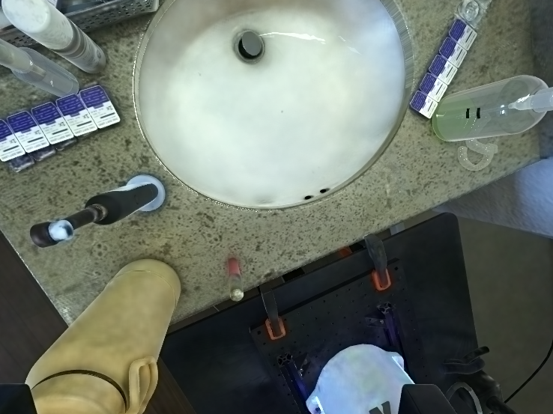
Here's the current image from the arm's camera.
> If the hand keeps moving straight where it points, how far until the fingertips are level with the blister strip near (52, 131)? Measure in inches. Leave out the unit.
11.0
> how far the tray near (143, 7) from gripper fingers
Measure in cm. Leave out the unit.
40.3
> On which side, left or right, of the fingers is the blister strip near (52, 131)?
left
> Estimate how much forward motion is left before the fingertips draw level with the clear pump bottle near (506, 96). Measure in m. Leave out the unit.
0.295
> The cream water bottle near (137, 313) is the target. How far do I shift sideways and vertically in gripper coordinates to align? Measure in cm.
left: 12.9 and down: 9.6
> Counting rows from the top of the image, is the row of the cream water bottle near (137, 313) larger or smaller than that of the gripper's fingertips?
smaller
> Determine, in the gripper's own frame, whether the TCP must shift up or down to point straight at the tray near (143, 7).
up
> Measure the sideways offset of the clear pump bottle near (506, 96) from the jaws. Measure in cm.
right: 30.2
